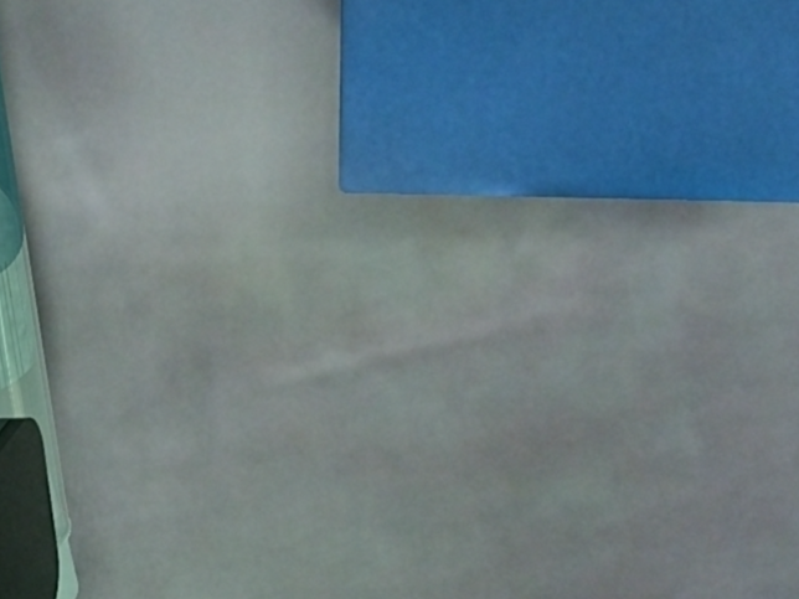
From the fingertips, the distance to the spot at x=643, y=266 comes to 10.9 cm.
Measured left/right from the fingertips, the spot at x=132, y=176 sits 5.5 cm left.
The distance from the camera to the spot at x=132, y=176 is 23.9 cm.
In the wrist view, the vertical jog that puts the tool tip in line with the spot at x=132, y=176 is 1.1 cm up.
